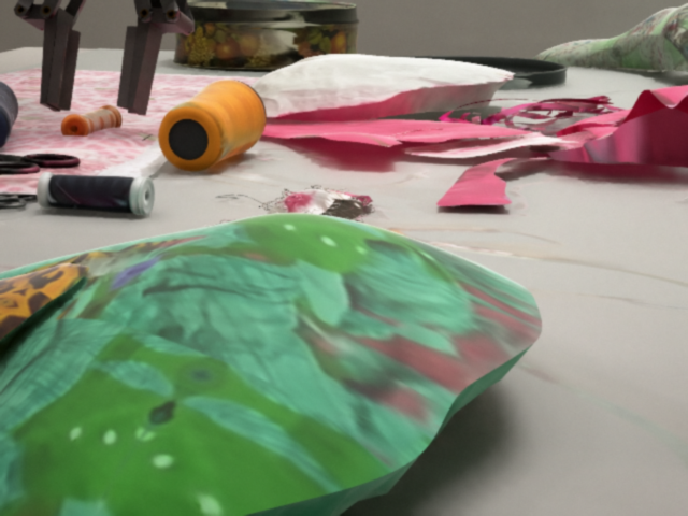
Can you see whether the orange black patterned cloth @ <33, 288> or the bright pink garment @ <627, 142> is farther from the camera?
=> My answer is the bright pink garment.
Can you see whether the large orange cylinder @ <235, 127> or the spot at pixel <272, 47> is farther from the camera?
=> My answer is the spot at pixel <272, 47>.
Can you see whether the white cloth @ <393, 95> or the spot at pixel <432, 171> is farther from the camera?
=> My answer is the white cloth @ <393, 95>.
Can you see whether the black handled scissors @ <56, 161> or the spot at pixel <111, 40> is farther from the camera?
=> My answer is the spot at pixel <111, 40>.
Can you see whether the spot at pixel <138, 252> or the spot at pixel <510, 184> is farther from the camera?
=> My answer is the spot at pixel <510, 184>.
